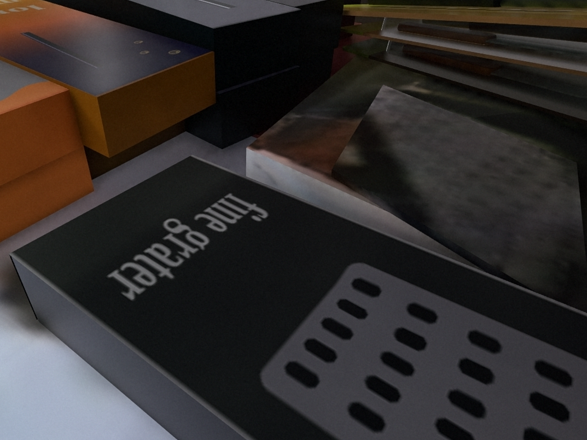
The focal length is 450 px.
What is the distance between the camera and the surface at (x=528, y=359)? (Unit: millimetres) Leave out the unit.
120
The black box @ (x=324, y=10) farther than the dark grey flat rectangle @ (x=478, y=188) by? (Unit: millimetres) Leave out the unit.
102
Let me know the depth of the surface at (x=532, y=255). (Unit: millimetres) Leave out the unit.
157
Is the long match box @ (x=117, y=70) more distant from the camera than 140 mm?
yes
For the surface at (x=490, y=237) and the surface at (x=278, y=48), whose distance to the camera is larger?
surface at (x=278, y=48)
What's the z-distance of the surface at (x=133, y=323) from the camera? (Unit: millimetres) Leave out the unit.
119
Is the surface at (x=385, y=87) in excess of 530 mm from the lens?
no
